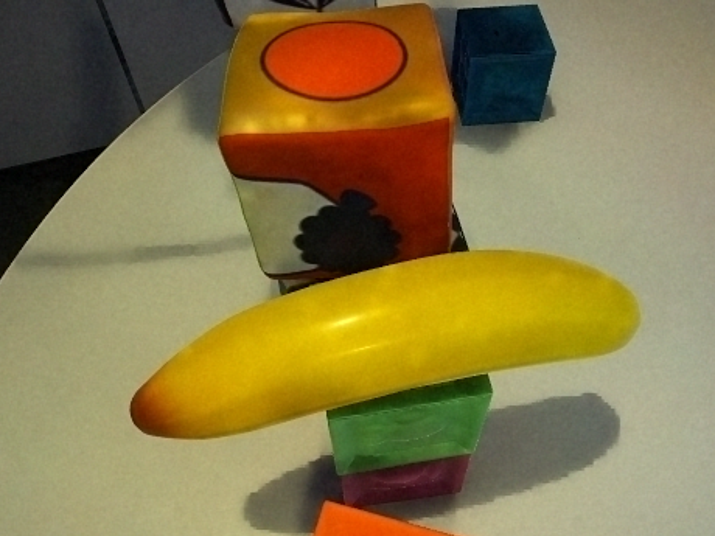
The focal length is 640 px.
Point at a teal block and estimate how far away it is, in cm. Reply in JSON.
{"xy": [496, 41], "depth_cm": 40.7}
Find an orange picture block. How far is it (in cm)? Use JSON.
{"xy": [341, 86], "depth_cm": 21.4}
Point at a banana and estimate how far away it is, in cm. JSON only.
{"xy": [408, 320], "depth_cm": 17.9}
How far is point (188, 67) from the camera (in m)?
1.425
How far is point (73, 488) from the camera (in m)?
0.299
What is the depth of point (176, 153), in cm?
43.0
